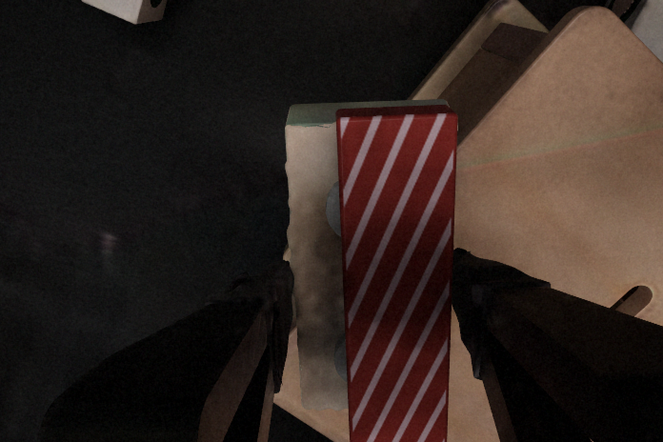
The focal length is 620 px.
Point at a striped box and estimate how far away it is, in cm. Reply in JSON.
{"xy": [398, 182], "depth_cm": 11.6}
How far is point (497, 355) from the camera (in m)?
0.12
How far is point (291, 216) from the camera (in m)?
0.13
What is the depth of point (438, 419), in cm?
13.7
